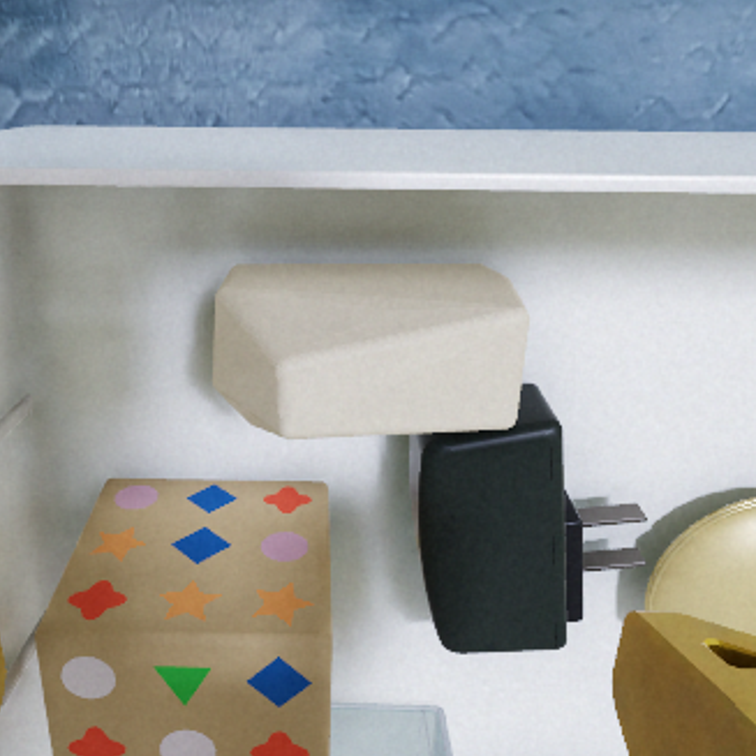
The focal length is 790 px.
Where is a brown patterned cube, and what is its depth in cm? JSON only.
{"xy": [202, 699], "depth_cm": 15.0}
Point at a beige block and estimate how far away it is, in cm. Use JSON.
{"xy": [264, 361], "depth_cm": 14.0}
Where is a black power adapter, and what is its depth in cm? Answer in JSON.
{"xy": [502, 567], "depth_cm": 17.6}
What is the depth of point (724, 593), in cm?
18.3
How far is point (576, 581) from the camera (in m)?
0.180
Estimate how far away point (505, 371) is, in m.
0.149
